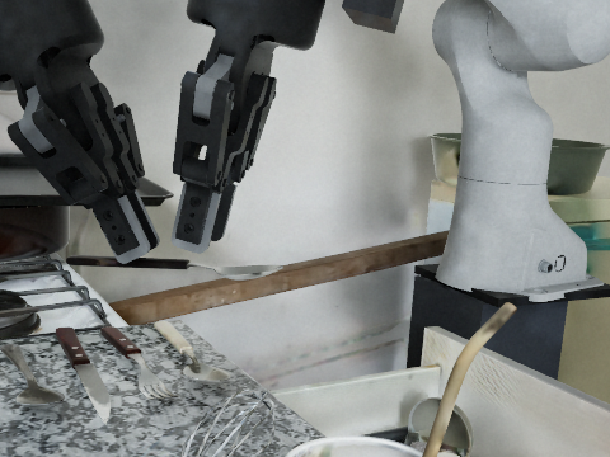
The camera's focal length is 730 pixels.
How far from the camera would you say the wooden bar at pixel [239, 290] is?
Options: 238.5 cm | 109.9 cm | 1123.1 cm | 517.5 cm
109.9 cm
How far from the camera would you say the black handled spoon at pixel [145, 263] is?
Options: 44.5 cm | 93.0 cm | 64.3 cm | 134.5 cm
44.5 cm
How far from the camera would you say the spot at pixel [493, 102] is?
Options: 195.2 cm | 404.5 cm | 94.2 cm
94.2 cm
